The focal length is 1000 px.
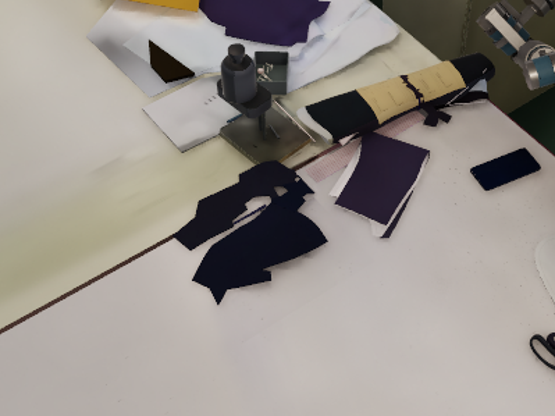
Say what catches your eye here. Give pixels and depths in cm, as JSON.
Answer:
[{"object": "notebook", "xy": [196, 109], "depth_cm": 253.3}]

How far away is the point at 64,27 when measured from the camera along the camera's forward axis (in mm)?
2753

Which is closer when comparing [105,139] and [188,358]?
[188,358]

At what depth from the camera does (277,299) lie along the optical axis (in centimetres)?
217.3

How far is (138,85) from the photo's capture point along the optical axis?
8.524 feet

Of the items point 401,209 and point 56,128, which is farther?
point 56,128

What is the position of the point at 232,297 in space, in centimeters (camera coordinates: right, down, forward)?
(-9.7, 19.4, 218.2)

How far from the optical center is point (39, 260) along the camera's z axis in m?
2.260

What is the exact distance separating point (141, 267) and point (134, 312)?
11.8cm

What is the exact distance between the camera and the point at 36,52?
2.693 m

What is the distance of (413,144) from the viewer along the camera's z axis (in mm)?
2449

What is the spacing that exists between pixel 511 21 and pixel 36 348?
4.168 ft

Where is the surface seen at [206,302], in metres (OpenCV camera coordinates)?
(-0.154, 0.205, 2.175)

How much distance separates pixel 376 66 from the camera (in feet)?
8.613

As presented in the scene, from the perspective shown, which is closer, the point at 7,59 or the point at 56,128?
the point at 56,128

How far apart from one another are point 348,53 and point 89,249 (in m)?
0.871

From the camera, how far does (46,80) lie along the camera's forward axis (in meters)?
2.625

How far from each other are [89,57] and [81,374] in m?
0.958
